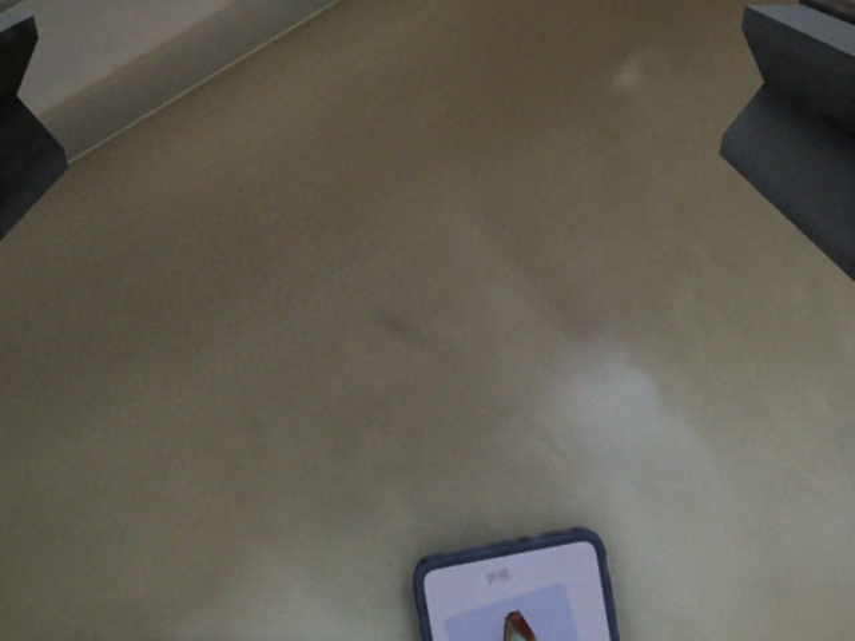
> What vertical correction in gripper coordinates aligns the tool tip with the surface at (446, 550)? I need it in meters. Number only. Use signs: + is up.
-0.222
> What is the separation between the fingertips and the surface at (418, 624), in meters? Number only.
0.262
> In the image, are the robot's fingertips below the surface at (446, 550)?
no
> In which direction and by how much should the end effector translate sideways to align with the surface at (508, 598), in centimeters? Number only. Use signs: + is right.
4.2
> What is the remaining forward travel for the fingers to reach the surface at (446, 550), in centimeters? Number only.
11.8
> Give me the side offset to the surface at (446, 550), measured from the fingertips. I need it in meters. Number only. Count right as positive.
0.018
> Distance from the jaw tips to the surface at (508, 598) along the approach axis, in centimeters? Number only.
10.4
